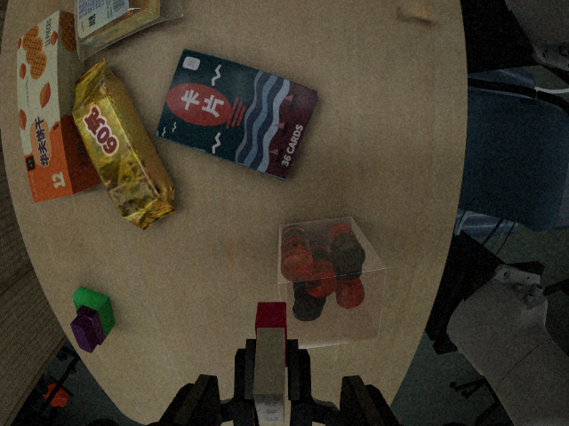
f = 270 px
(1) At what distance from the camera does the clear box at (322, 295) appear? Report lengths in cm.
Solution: 19.6 cm.
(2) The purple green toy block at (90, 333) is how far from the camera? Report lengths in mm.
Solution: The camera is 283 mm from the purple green toy block at (90, 333).
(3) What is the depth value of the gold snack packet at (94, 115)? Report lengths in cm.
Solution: Close to 21.0 cm.
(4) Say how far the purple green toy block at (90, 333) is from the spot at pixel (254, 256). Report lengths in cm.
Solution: It comes to 27.6 cm.
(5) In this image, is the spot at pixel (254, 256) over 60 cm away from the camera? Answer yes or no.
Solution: no
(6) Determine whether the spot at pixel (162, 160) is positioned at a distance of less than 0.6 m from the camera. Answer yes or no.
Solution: yes
